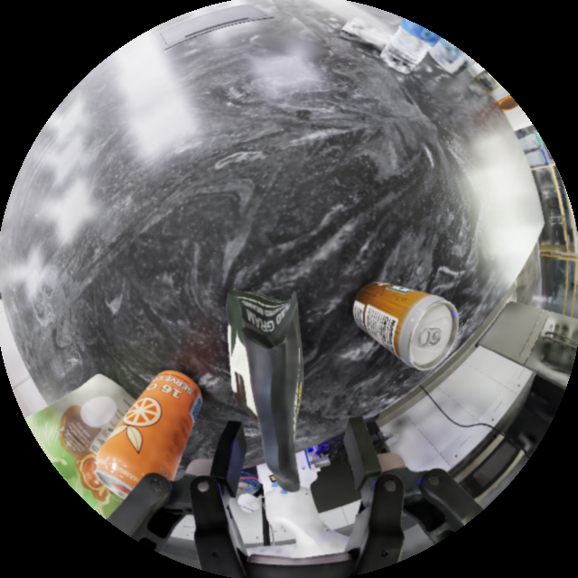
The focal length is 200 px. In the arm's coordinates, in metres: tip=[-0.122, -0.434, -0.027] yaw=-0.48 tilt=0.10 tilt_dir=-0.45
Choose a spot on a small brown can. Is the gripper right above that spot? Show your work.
Small brown can: pixel (417, 327)
Where the gripper would land: (293, 423)
Error right in the picture ≈ 0.087 m
Error up in the picture ≈ 0.050 m
Picture right, in the arm's axes = (cos(yaw), sin(yaw)) = (cos(-0.48), sin(-0.48)) = (0.887, -0.462)
Picture up, in the arm's axes = (-sin(yaw), cos(yaw)) = (0.462, 0.887)
Move = error right · picture right + error up · picture up = 0.087 · (0.887, -0.462) + 0.050 · (0.462, 0.887) = (0.100, 0.004) m
Target = tip + move = (-0.122, -0.434) + (0.100, 0.004) = (-0.022, -0.430) m
Length of the move = √(0.100² + 0.004²) = 0.100 m
Lined up (within 0.02 m)? 0.100 ≥ 0.02, so no
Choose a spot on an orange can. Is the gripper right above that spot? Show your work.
Orange can: pixel (157, 433)
Where the gripper would land: (293, 423)
Error right in the picture ≈ -0.108 m
Error up in the picture ≈ -0.039 m
Picture right, in the arm's axes = (cos(yaw), sin(yaw)) = (cos(-0.48), sin(-0.48)) = (0.887, -0.462)
Picture up, in the arm's axes = (-sin(yaw), cos(yaw)) = (0.462, 0.887)
Move = error right · picture right + error up · picture up = -0.108 · (0.887, -0.462) + (-0.039) · (0.462, 0.887) = (-0.114, 0.015) m
Target = tip + move = (-0.122, -0.434) + (-0.114, 0.015) = (-0.236, -0.419) m
Length of the move = √((-0.114)² + 0.015²) = 0.115 m
Lined up (within 0.02 m)? 0.115 ≥ 0.02, so no
